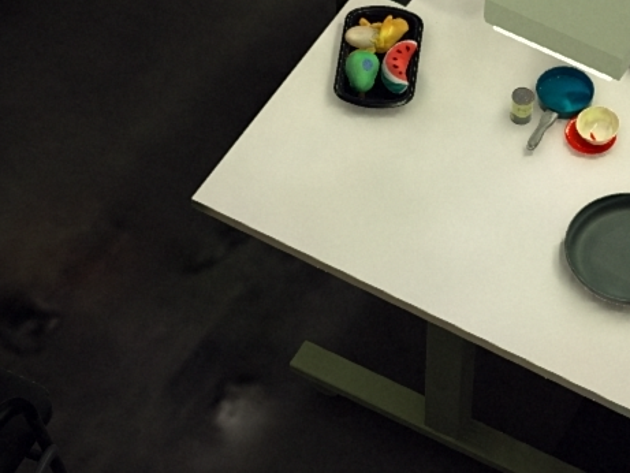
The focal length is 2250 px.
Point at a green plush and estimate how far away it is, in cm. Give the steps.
Location: (366, 71)
Edges: (362, 50), (362, 97)
Size in pixels = 97 - 50 = 47 px
Actual size: about 8.8 cm
Depth = focal length * actual size / size in pixels = 2250 * 8.8 / 47 = 421.3 cm
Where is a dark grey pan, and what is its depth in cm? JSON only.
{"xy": [601, 248], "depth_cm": 408.0}
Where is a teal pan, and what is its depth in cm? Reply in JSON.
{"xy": [554, 99], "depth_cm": 430.9}
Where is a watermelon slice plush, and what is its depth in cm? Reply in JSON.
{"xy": [401, 55], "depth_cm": 430.3}
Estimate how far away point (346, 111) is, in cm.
428.1
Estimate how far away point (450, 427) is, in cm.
455.3
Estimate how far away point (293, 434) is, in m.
4.70
